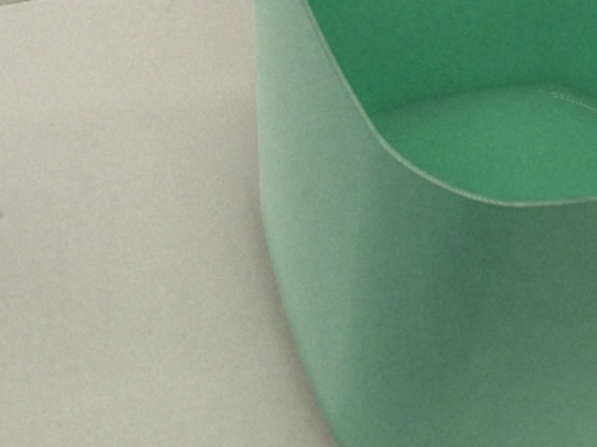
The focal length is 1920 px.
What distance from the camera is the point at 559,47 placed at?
84.2 cm

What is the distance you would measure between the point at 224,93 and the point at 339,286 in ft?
0.72

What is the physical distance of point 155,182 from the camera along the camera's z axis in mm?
835

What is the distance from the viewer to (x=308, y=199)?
65.7cm

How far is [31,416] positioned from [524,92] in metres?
0.26

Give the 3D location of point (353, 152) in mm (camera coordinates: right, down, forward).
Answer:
(16, -21, 571)

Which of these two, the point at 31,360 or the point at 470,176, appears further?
the point at 470,176

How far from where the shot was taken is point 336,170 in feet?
1.96

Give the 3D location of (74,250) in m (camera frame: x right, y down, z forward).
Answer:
(-0.094, 0.011, 0.816)

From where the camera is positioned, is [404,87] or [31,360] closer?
[31,360]

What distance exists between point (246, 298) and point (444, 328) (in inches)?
8.05

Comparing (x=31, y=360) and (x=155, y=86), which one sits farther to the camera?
(x=155, y=86)

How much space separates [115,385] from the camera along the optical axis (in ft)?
2.58

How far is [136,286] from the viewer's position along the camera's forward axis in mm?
810

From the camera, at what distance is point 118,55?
866 millimetres

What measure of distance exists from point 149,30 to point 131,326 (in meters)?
0.15

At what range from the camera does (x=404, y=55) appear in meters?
0.82

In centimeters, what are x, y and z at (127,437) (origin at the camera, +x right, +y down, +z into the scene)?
(-6.8, 8.5, 77.6)

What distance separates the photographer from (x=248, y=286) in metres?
0.81

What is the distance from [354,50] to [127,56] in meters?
0.12

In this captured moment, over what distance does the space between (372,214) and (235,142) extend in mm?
271
